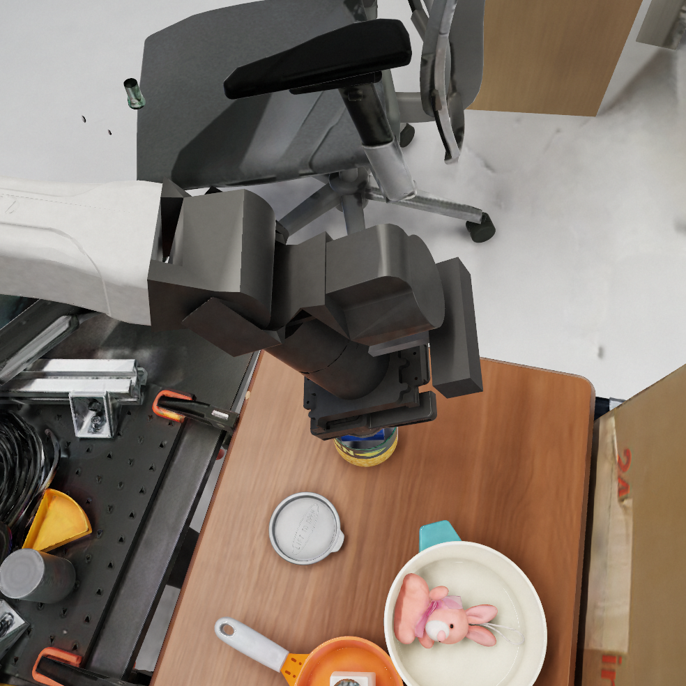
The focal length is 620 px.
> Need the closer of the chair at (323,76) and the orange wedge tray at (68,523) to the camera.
orange wedge tray
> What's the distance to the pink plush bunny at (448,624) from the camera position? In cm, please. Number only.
50.3
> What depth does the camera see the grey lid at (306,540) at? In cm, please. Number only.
57.2
